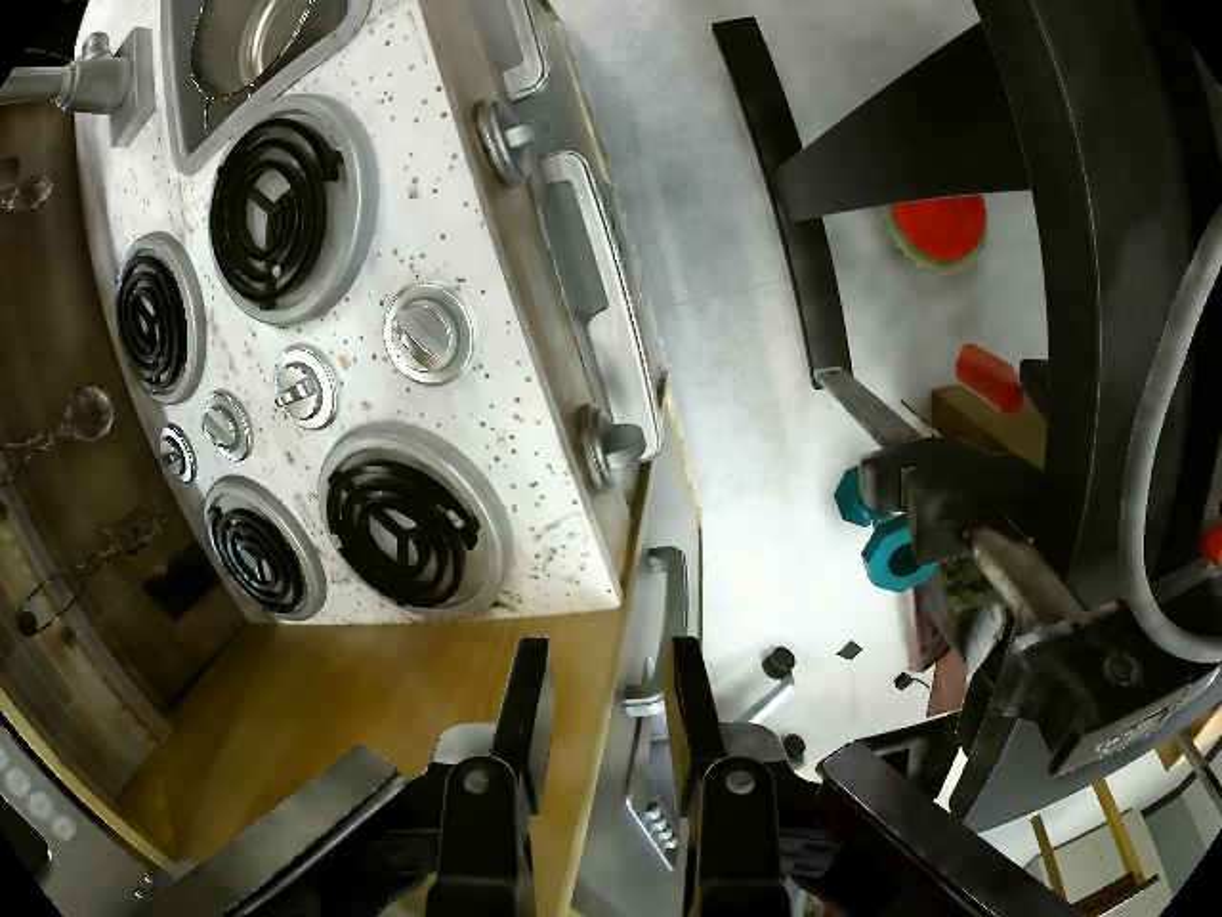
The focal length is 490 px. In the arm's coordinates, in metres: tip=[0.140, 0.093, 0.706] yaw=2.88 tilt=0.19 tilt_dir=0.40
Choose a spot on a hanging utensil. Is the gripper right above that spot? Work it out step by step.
Hanging utensil: at (153, 526)
Spot straight below the gripper: (677, 303)
Error right in the picture: about -0.360 m
Error up in the picture: about -0.061 m
Picture right, in the arm's axes = (cos(yaw), sin(yaw)) = (cos(2.88), sin(2.88)) = (-0.966, 0.259)
Picture up, in the arm's axes = (-sin(yaw), cos(yaw)) = (-0.259, -0.966)
Move = error right * picture right + error up * picture up = -0.360 * (-0.966, 0.259) + (-0.061) * (-0.259, -0.966) = (0.364, -0.034) m
New position = tip + move = (0.140, 0.093) + (0.364, -0.034) = (0.504, 0.059) m
Length of the move = sqrt(0.364^2 + (-0.034)^2) = 0.366 m
Lined up (within 0.02 m)? 0.366 >= 0.02, so no
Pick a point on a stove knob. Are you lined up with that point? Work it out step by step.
Stove knob: at (424, 319)
Spot straight below the gripper: (677, 303)
Error right in the picture: about -0.108 m
Error up in the picture: about 0.061 m, ignoring height (the point only appears below the landing spot because of the viewpoint)
Picture right, in the arm's axes = (cos(yaw), sin(yaw)) = (cos(2.88), sin(2.88)) = (-0.966, 0.259)
Picture up, in the arm's axes = (-sin(yaw), cos(yaw)) = (-0.259, -0.966)
Move = error right * picture right + error up * picture up = -0.108 * (-0.966, 0.259) + 0.061 * (-0.259, -0.966) = (0.089, -0.087) m
New position = tip + move = (0.140, 0.093) + (0.089, -0.087) = (0.229, 0.006) m
Length of the move = sqrt(0.089^2 + (-0.087)^2) = 0.124 m
Lined up (within 0.02 m)? 0.124 >= 0.02, so no
